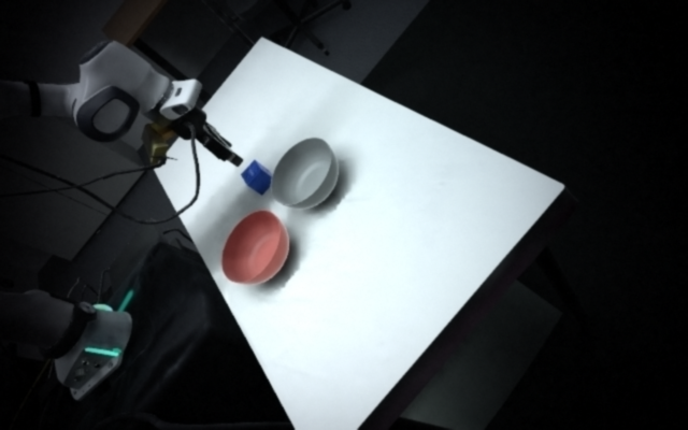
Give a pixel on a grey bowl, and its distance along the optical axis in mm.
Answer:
(311, 167), 1051 mm

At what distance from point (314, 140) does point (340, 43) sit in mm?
1839

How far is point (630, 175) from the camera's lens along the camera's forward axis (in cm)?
136.1

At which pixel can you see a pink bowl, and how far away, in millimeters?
(259, 240), 1038 millimeters

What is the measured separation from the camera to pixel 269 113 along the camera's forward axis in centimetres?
128.6

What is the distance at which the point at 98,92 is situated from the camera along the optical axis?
0.80 metres

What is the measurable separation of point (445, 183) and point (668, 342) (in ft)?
2.66

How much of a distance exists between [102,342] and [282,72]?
0.89 m

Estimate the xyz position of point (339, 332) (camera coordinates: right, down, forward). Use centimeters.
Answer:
(-0.9, 21.6, 80.7)

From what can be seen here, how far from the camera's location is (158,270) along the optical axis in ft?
3.79

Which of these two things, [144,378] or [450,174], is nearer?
[450,174]

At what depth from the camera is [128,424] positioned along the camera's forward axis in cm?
93.7

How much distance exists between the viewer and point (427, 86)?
2.04 metres

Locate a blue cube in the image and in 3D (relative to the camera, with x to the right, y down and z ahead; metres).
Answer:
(256, 180), at (-0.218, -0.087, 1.092)

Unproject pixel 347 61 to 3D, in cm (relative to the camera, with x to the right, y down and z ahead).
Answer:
(2.1, -87.2, 250.1)

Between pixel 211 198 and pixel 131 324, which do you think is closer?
pixel 131 324

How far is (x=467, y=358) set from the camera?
4.570 feet

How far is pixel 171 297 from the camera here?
3.486ft

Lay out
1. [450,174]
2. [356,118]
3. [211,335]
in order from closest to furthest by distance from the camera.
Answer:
[450,174], [211,335], [356,118]

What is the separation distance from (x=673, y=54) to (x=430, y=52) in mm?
991
